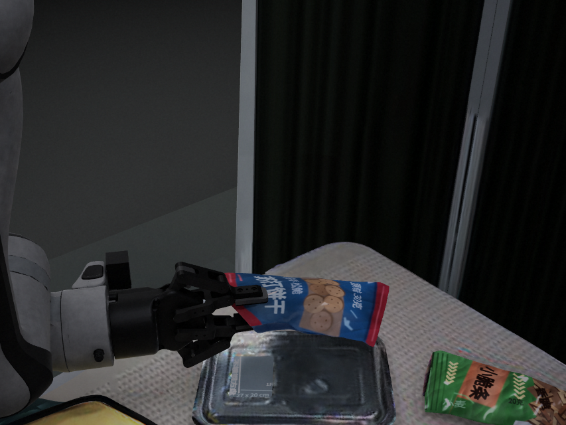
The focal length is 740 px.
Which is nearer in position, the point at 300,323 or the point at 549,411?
the point at 300,323

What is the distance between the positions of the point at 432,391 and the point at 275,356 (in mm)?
217

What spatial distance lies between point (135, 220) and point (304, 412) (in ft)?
6.263

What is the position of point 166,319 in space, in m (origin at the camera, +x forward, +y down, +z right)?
(0.815, 0.117, -0.127)

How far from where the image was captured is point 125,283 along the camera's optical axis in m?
0.856

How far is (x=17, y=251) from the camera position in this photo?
2.341 feet

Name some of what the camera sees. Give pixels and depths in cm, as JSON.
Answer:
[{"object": "green snack bag", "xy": [531, 404], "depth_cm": 91.1}]

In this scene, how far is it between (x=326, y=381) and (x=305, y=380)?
1.07 inches

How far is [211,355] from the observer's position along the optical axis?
85.2 cm

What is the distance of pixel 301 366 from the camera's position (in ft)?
3.282

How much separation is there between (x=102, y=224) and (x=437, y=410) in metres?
1.995

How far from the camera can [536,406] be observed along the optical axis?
91.1 centimetres

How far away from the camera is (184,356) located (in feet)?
2.803

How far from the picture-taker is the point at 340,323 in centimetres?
82.3

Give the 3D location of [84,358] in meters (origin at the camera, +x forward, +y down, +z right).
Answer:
(0.777, 0.153, -0.207)

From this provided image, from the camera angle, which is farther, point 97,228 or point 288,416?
point 97,228

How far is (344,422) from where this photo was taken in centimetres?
91.4

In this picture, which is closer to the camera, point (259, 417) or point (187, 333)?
point (187, 333)
